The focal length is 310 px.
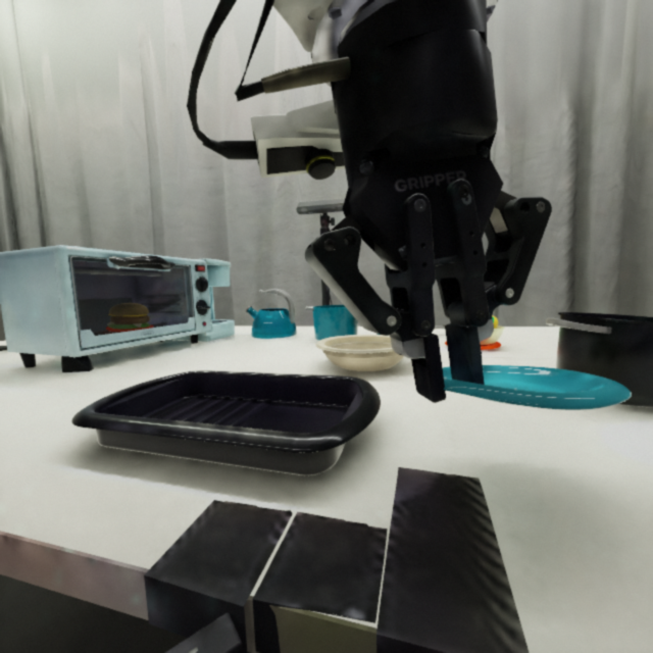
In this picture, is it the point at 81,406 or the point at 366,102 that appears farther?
the point at 81,406

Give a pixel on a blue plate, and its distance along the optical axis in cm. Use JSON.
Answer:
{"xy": [532, 387], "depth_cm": 19.2}

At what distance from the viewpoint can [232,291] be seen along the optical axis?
1.383 meters

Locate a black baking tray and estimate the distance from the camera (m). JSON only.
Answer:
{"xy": [193, 402], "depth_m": 0.351}

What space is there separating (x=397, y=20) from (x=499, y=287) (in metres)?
0.125

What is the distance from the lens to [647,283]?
0.956 m

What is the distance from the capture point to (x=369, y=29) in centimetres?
12.7

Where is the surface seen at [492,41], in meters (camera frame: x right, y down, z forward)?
(0.517, -0.890, 0.977)

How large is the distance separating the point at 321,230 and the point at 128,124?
3.739 feet

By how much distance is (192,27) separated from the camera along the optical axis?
1.287 meters

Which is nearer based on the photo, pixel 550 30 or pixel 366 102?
pixel 366 102

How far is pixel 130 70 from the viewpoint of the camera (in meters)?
1.391

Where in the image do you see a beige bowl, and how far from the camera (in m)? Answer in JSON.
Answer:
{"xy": [357, 351], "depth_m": 0.431}

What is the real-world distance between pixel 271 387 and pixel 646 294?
4.003 ft

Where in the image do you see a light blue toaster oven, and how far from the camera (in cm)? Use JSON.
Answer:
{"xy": [128, 309], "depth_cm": 57.8}

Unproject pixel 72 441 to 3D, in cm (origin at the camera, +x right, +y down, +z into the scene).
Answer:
(-21.9, 9.9, 27.0)

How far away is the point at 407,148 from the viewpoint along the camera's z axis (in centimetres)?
14.1

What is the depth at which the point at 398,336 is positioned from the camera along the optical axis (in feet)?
0.539

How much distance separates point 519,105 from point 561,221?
15.20 inches

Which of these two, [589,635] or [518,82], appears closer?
[589,635]

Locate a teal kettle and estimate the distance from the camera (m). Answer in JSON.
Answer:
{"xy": [263, 325], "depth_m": 0.813}

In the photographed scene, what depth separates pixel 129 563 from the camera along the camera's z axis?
145 millimetres
